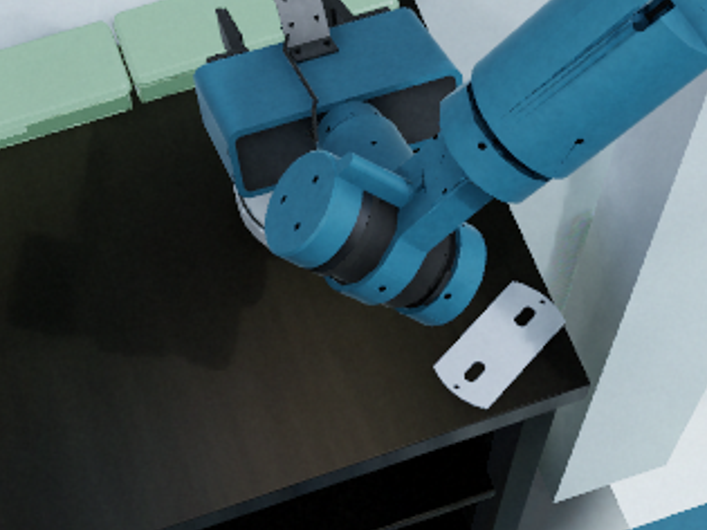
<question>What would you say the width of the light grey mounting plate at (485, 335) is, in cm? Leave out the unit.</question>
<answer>4.4</answer>
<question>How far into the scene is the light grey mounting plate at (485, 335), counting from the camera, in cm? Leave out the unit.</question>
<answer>105.4</answer>
